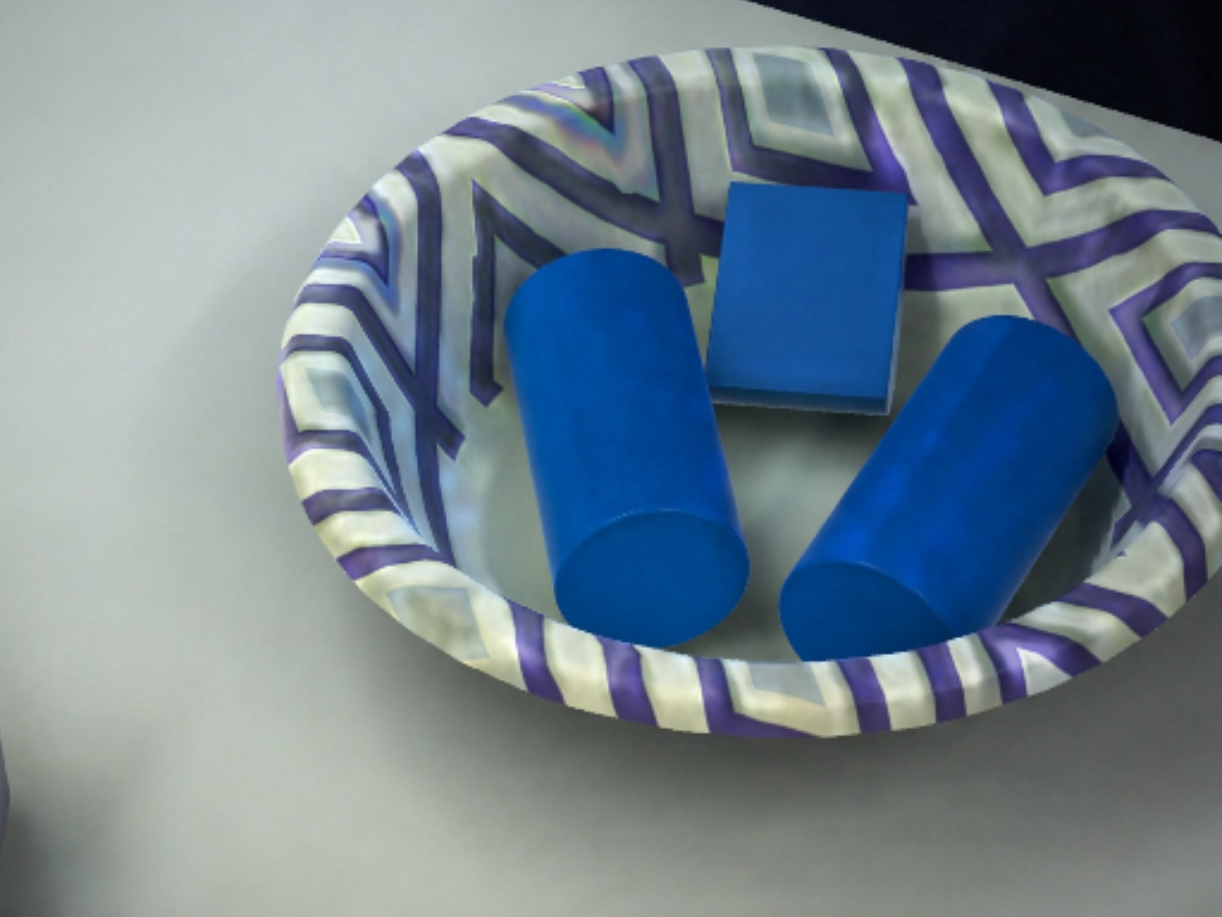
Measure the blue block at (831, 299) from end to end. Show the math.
Physical span: about 2.9 cm
Endpoints: (716, 291), (901, 304)
Span in the image = sqrt((901 - 716)^2 + (304 - 291)^2) = 185 px
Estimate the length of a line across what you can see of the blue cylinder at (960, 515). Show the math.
Physical span: about 2.9 cm
Endpoints: (871, 454), (1033, 565)
Span in the image = sqrt((1033 - 871)^2 + (565 - 454)^2) = 196 px
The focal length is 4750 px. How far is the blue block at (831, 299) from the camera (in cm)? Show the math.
Depth = focal length * physical span / span in the image = 4750 * 2.9 / 185 = 74.5 cm
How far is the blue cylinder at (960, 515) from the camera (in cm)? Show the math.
Depth = focal length * physical span / span in the image = 4750 * 2.9 / 196 = 70.3 cm
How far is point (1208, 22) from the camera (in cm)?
202.9
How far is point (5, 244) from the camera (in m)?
0.796
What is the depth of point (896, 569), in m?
0.687
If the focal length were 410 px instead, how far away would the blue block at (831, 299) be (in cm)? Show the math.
Depth = focal length * physical span / span in the image = 410 * 2.9 / 185 = 6.4 cm
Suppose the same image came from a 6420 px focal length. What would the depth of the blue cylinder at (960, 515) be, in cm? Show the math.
Depth = focal length * physical span / span in the image = 6420 * 2.9 / 196 = 95.0 cm
